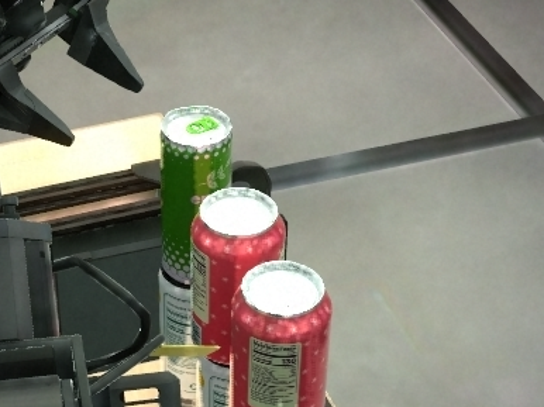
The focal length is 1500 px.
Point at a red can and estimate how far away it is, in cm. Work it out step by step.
Position in the image: (291, 323)
Edges: (229, 351), (328, 355)
Apparent size = √((328 - 229)² + (355 - 351)²) = 99 px
Physical size ≈ 6.5 cm
Distance from the camera = focal length × physical size / apparent size = 1500 × 6.5 / 99 = 98.5 cm
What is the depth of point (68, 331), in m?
1.42
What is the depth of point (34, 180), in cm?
161.0
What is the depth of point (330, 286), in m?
2.75
